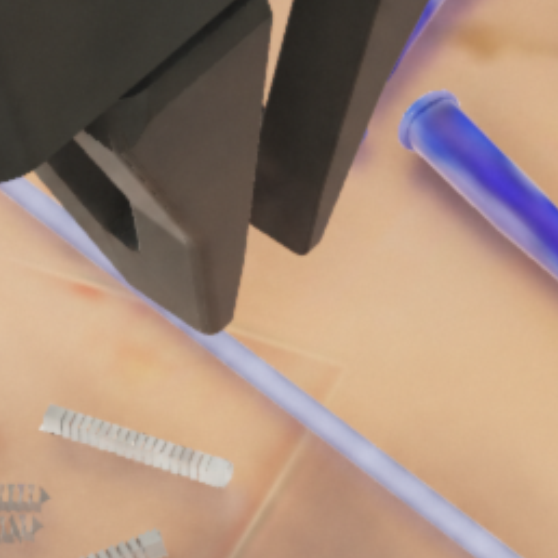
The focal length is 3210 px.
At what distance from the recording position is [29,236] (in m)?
0.400

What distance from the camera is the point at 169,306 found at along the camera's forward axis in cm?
35.6

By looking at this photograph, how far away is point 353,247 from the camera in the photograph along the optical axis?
390mm

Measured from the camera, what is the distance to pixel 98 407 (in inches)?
14.99

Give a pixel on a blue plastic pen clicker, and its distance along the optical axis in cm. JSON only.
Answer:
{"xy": [448, 152], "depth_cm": 38.9}

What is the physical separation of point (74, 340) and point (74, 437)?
0.017 meters

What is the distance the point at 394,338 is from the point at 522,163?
0.099 ft

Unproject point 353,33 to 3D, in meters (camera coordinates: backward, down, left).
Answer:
(-0.319, -0.024, -0.007)

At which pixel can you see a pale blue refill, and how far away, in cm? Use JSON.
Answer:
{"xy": [394, 474], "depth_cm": 36.4}

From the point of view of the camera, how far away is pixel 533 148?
0.396 m

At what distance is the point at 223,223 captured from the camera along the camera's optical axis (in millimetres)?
326

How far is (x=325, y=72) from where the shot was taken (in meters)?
0.329

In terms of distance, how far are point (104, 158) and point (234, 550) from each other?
3.10 inches

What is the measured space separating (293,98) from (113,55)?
0.062 meters

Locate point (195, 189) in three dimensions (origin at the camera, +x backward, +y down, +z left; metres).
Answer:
(-0.309, -0.009, 0.008)

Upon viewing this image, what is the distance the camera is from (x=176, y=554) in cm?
36.5
